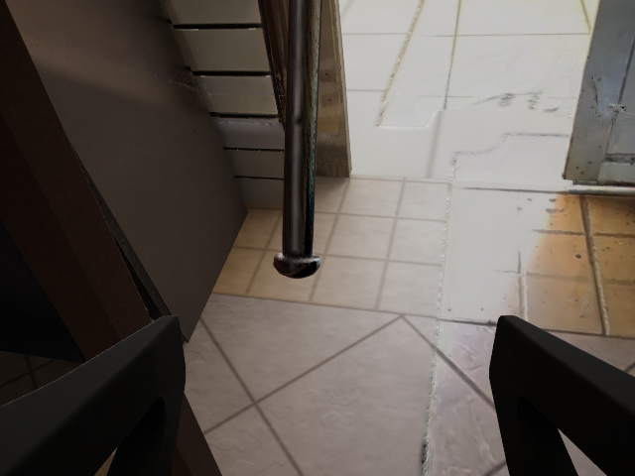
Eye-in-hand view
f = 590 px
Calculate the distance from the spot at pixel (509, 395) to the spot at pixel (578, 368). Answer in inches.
Roughly 1.0 inches.
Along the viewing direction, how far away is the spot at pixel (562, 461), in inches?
Roughly 3.6 inches.
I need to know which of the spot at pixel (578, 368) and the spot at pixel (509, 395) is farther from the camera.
The spot at pixel (509, 395).
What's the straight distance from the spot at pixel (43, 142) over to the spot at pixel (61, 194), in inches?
Roughly 1.5 inches.
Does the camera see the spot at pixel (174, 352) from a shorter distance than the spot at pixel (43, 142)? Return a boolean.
True
